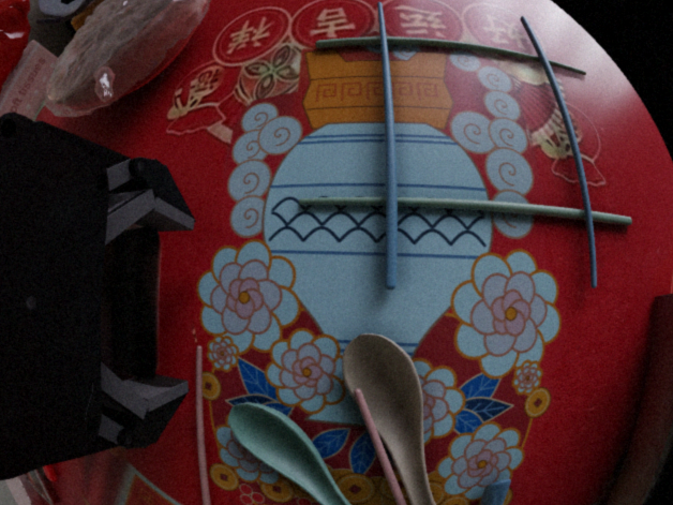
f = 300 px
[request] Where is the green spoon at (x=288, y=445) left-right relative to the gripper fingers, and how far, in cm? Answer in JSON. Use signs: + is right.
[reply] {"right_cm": 6.2}
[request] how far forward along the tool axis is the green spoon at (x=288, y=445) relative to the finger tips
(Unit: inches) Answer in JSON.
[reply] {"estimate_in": 0.4}
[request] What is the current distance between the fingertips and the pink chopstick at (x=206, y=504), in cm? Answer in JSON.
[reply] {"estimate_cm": 14.6}
